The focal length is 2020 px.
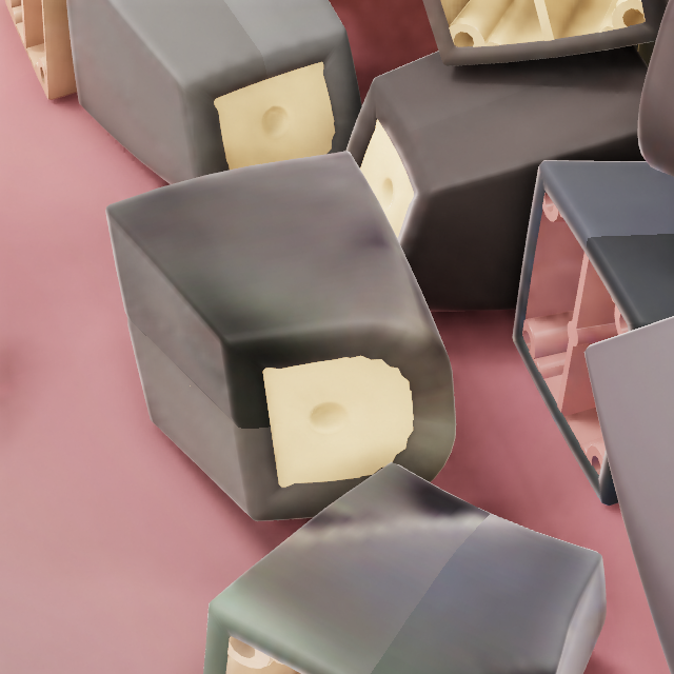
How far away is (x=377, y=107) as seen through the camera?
0.486m

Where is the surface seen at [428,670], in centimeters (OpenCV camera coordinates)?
(1.6, 5.7, 34.6)

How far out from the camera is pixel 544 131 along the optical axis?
46.3 centimetres

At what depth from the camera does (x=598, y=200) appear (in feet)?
1.437

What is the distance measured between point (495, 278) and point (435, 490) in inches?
3.95

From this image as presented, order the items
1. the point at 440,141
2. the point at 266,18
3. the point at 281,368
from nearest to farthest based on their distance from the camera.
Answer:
1. the point at 281,368
2. the point at 440,141
3. the point at 266,18

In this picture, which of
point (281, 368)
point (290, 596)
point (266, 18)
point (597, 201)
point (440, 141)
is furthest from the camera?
point (266, 18)

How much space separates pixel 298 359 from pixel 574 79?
119mm

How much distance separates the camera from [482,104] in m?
0.474

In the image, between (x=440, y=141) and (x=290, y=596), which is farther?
(x=440, y=141)

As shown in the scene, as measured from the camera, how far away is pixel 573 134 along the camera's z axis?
460mm

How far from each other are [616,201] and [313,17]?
0.107 metres

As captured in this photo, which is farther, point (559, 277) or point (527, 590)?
point (559, 277)

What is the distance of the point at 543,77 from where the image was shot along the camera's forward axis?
47.6cm

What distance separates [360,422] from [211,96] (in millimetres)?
121

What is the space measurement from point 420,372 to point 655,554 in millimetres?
58

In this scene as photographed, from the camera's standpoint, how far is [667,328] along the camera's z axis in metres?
0.397

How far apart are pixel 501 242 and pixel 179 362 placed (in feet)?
0.287

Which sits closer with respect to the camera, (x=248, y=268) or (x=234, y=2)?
(x=248, y=268)

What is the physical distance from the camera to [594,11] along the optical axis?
0.472 m

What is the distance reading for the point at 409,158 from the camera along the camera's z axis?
47.1 centimetres

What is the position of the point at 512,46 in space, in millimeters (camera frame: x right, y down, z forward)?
(41, -68, 470)

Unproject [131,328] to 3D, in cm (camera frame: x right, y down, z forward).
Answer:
(-4.6, -0.2, 45.2)
